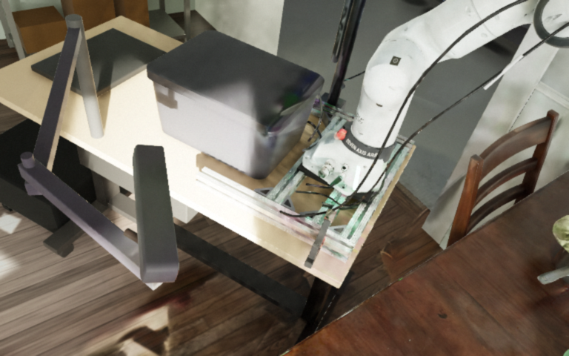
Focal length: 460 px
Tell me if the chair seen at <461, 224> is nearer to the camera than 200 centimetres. Yes.
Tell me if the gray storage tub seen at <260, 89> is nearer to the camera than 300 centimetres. Yes.
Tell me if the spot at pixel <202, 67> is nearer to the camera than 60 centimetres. No.
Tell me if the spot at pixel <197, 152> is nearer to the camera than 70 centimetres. No.
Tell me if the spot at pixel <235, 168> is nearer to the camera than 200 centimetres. Yes.
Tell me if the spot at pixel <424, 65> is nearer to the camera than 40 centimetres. No.
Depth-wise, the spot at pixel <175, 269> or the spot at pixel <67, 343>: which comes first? The spot at pixel <175, 269>.
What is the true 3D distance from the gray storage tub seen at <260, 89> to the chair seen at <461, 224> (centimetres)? Approx. 63.6 centimetres.
